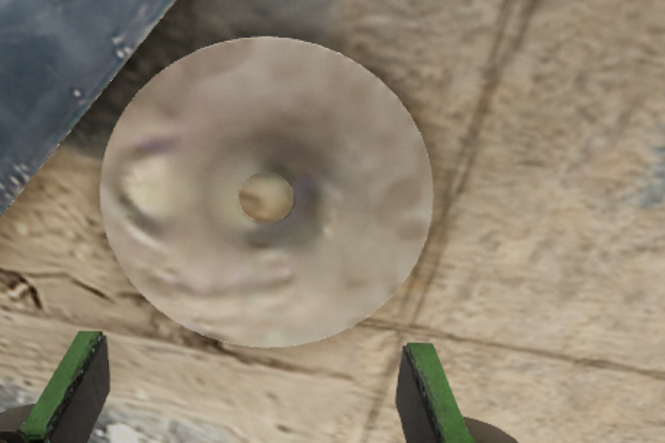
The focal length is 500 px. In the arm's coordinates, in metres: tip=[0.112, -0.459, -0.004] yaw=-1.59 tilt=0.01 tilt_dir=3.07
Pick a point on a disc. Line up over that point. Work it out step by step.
Disc: at (381, 163)
Where the gripper would land: (256, 326)
Error right in the image ≈ 0.036 m
Error up in the image ≈ 0.059 m
Image right, in the arm's axes = (cos(yaw), sin(yaw)) = (cos(-1.59), sin(-1.59)) = (-0.019, -1.000)
Image up, in the arm's axes = (-sin(yaw), cos(yaw)) = (1.000, -0.019)
Move = error right · image right + error up · image up = 0.036 · (-0.019, -1.000) + 0.059 · (1.000, -0.019) = (0.058, -0.037) m
Goal = tip + move = (0.112, -0.459) + (0.058, -0.037) = (0.170, -0.496) m
Length of the move = √(0.058² + (-0.037)²) = 0.069 m
Lined up before the move (within 0.02 m)? 0.069 ≥ 0.02, so no
